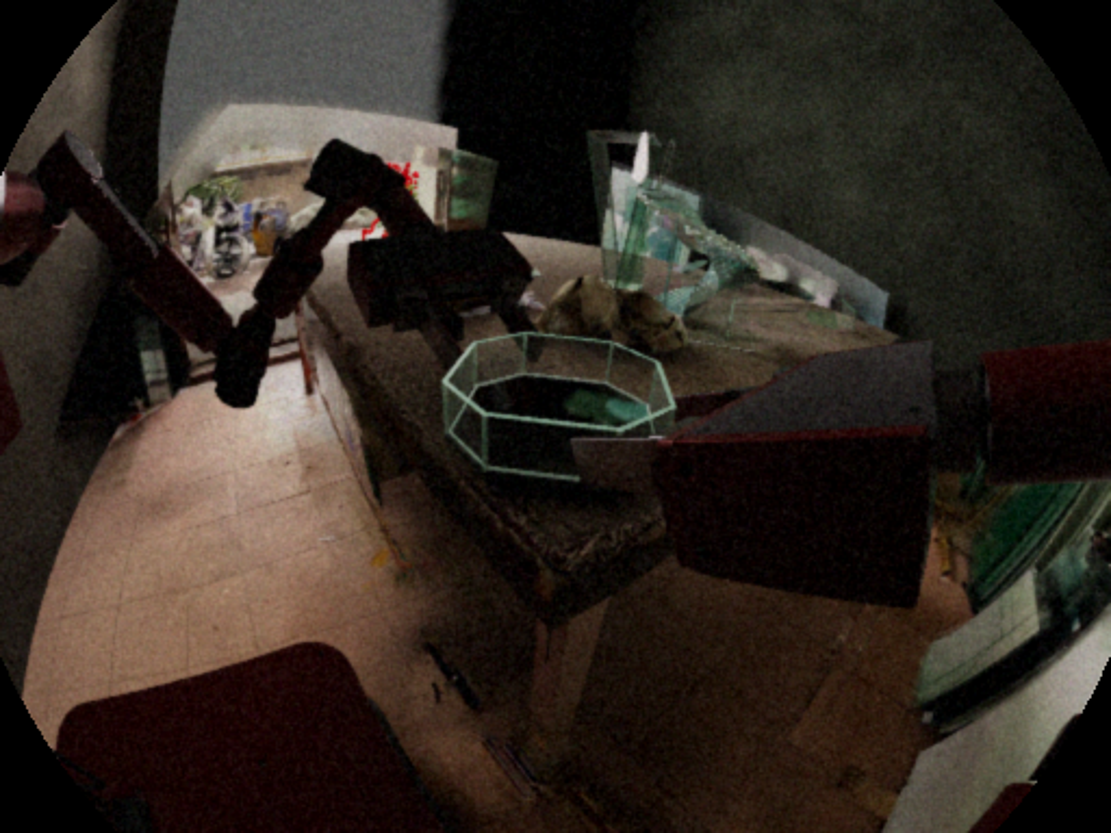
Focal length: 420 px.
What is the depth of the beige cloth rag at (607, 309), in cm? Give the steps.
Physical size ≈ 15.2 cm
Endpoints: (549, 301), (683, 321)
Apparent size = √((683 − 549)² + (321 − 301)²) = 135 px
Depth = focal length × physical size ÷ apparent size = 420 × 15.2 ÷ 135 = 47.3 cm
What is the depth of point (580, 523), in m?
0.209
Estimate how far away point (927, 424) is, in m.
0.061
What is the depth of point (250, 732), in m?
0.330
